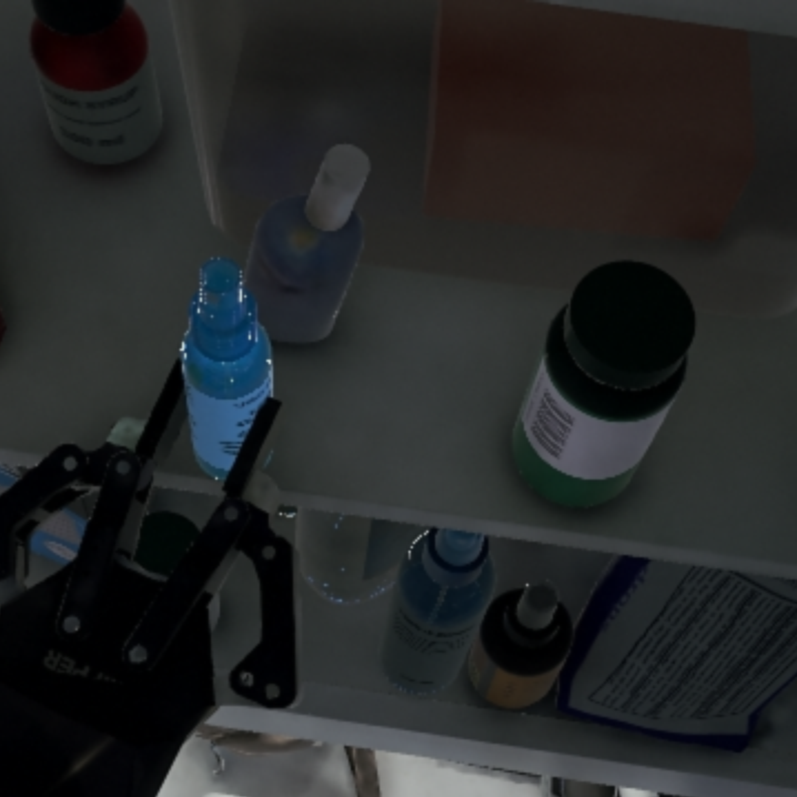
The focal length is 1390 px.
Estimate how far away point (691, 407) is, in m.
0.56
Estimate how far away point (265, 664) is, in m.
0.47
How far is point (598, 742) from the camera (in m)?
0.76
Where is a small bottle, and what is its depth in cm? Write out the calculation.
Position in the image: (283, 269)
Edges: (249, 254), (348, 287)
Size in the image = sqrt((348 - 249)^2 + (287 - 254)^2) = 104 px
True size ≈ 3.9 cm
Distance from the camera = focal length * true size / size in the image = 1390 * 3.9 / 104 = 52.1 cm
